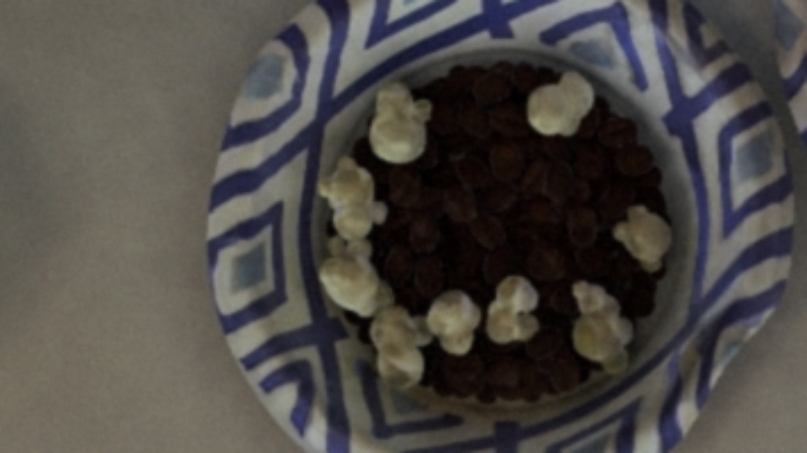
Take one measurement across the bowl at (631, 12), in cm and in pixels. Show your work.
Real size ≈ 14.5 cm
Edge pixels: (256, 55), (715, 382)
Apparent size = sqrt((715 - 256)^2 + (382 - 55)^2) = 564 px
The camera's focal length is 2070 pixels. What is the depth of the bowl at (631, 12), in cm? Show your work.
Depth = focal length * real size / apparent size = 2070 * 14.5 / 564 = 53.2 cm
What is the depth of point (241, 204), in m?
0.539
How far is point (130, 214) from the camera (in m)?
0.580
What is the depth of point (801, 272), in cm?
55.9
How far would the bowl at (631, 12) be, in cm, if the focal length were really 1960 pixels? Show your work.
Depth = focal length * real size / apparent size = 1960 * 14.5 / 564 = 50.4 cm
